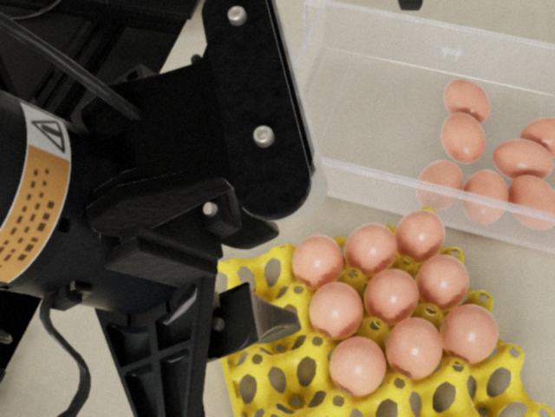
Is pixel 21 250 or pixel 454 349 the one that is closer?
pixel 21 250

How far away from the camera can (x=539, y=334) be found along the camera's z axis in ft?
1.738

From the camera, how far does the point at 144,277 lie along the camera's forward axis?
0.667 ft

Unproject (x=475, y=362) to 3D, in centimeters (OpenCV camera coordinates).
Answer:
(15.4, 12.0, 47.5)

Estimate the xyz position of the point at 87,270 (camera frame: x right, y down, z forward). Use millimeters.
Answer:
(-58, 19, 188)

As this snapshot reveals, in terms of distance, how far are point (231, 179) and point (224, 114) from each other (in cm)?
2.1

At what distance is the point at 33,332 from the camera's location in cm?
52.6

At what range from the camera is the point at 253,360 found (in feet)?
1.682

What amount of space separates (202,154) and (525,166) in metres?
0.500

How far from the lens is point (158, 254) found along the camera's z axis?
0.190 metres

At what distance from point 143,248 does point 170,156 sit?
1.22 inches

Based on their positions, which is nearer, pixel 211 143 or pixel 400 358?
pixel 211 143

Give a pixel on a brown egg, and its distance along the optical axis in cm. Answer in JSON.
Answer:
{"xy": [373, 251], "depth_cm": 50.0}

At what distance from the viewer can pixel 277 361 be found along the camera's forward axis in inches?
18.61

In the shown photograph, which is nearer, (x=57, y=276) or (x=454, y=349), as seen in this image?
(x=57, y=276)

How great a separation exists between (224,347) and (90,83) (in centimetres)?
10.8

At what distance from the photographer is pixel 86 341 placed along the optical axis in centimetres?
52.1

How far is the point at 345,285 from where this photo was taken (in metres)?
0.478
